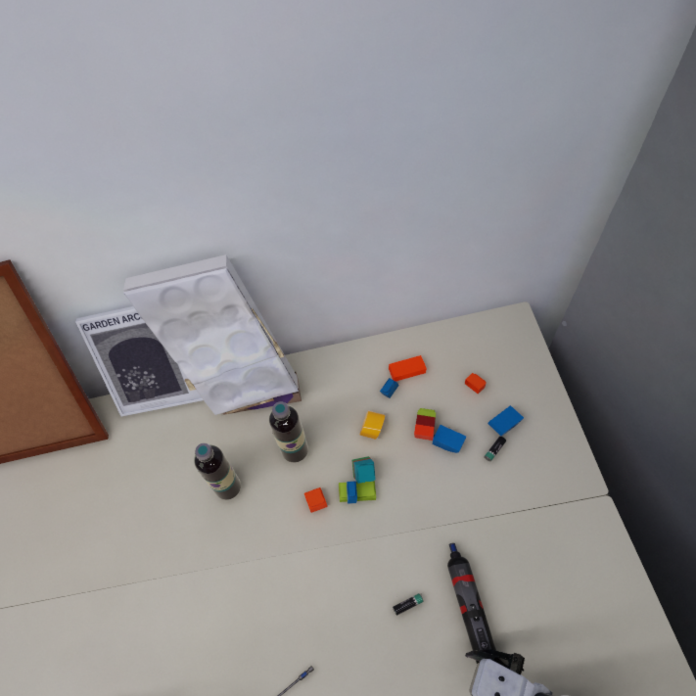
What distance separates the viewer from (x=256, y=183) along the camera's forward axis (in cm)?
89.8

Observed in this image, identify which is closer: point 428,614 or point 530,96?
point 530,96

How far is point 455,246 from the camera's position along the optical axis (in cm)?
111.2

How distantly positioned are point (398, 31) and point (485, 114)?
190 mm

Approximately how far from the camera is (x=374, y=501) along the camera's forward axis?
1.08 meters

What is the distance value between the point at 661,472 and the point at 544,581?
310 mm

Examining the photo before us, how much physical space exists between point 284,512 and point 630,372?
63.1 centimetres

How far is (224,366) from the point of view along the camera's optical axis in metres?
1.07

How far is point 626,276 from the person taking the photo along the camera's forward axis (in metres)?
1.01

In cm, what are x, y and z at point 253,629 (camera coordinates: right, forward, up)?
(-16.1, 97.6, -46.4)

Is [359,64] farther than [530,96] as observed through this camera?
No

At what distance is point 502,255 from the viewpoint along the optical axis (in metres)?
1.16

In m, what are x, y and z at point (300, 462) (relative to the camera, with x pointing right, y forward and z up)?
(-0.097, 1.128, -0.214)

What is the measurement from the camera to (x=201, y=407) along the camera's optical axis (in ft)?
3.94

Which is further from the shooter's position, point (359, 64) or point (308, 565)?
point (308, 565)

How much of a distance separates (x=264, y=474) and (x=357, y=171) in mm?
560

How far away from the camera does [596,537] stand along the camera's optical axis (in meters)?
1.04
